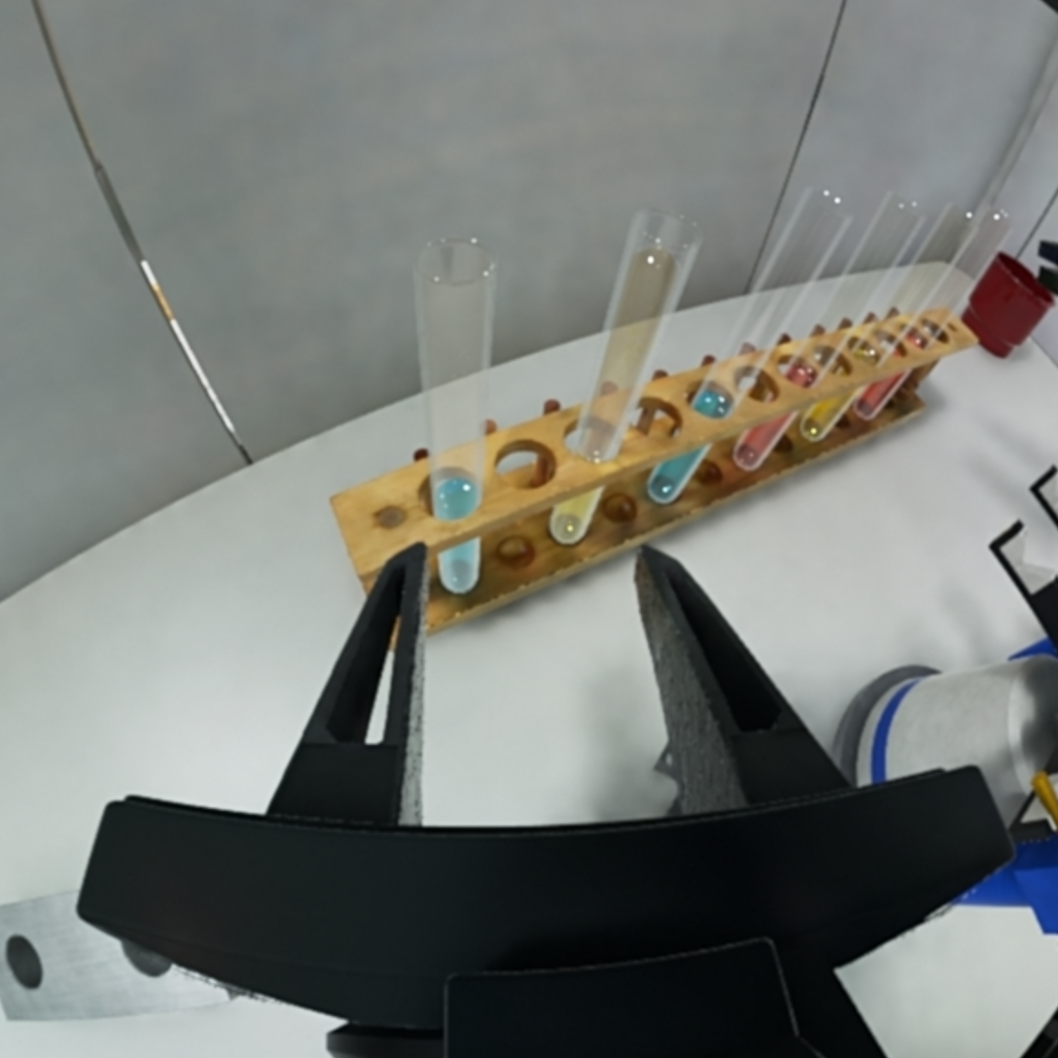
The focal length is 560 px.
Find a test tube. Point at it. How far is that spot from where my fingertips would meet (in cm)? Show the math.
Where the fingertips would meet: pixel (533, 563), depth ≈ 12.1 cm
Test tube: pixel (449, 359), depth ≈ 12.1 cm
Ahead = object depth - fingertip depth = 12.1 - 12.1 = 0.0 cm
Right of the fingertips ≈ -1.9 cm
Down from the fingertips ≈ -4.6 cm
Total distance = √(ahead² + right² + down²) = √(0.0² + (-1.9)² + (-4.6)²) = 5.0 cm
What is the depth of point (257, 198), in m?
0.181
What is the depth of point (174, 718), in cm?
23.7
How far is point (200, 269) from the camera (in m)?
0.194
